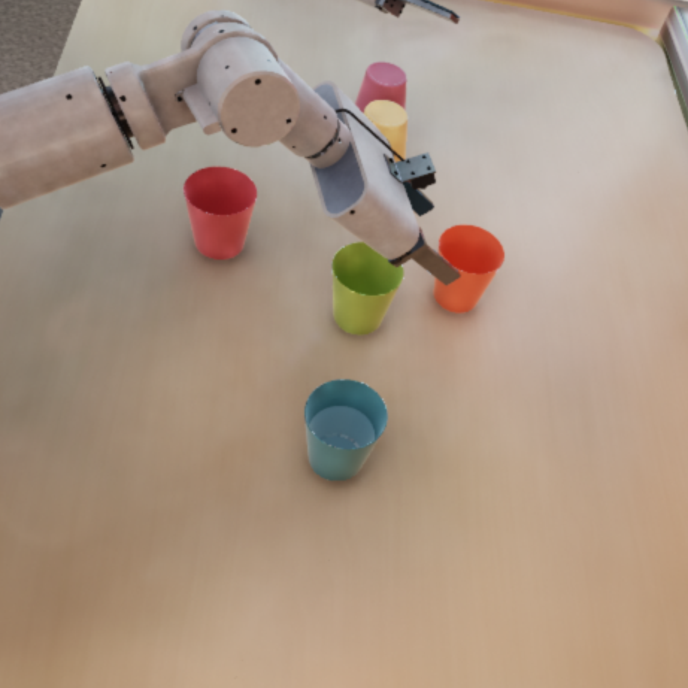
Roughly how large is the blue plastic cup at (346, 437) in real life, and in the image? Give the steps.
Physical span ≈ 9.9 cm
Endpoints: (346, 379), (346, 480)
Apparent span = 480 − 379 = 101 px
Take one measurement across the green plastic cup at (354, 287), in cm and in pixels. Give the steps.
Physical span ≈ 6.8 cm
Endpoints: (332, 276), (389, 304)
Apparent span = √((389 − 332)² + (304 − 276)²) = 64 px
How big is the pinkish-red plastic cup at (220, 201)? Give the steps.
Physical span ≈ 10.1 cm
Endpoints: (220, 167), (220, 259)
Apparent span = 259 − 167 = 92 px
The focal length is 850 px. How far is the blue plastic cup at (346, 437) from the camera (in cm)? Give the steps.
Distance from the camera = focal length × physical span ÷ apparent span = 850 × 9.9 ÷ 101 = 83.3 cm
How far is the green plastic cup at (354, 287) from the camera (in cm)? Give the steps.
Distance from the camera = focal length × physical span ÷ apparent span = 850 × 6.8 ÷ 64 = 90.3 cm
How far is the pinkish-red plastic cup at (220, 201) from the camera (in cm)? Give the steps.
Distance from the camera = focal length × physical span ÷ apparent span = 850 × 10.1 ÷ 92 = 93.3 cm
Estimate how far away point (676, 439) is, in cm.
95.3
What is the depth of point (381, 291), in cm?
94.7
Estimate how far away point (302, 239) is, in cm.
100.3
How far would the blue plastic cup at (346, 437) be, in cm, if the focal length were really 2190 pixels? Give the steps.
Distance from the camera = focal length × physical span ÷ apparent span = 2190 × 9.9 ÷ 101 = 214.7 cm
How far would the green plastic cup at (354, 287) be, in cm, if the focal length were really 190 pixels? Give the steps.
Distance from the camera = focal length × physical span ÷ apparent span = 190 × 6.8 ÷ 64 = 20.2 cm
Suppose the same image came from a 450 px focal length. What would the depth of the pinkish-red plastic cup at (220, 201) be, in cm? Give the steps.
Distance from the camera = focal length × physical span ÷ apparent span = 450 × 10.1 ÷ 92 = 49.4 cm
